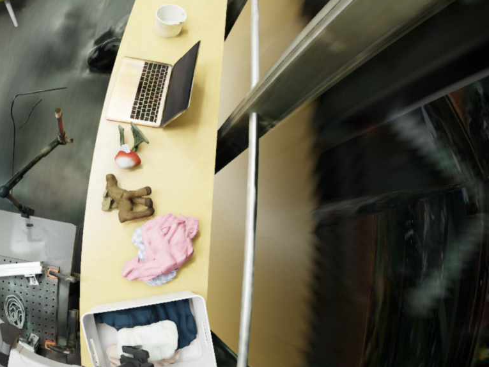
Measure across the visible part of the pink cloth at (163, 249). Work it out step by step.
Real span ≈ 24.9 cm
Endpoints: (147, 281), (181, 214)
Apparent span = √((181 − 147)² + (281 − 214)²) = 75 px
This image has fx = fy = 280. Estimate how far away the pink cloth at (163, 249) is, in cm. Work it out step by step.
Depth = focal length × real span ÷ apparent span = 280 × 24.9 ÷ 75 = 93.0 cm
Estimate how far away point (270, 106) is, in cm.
89.3
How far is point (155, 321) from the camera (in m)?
0.859
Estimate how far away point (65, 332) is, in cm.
80.6
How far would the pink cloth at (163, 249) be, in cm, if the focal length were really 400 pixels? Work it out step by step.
Depth = focal length × real span ÷ apparent span = 400 × 24.9 ÷ 75 = 132.8 cm
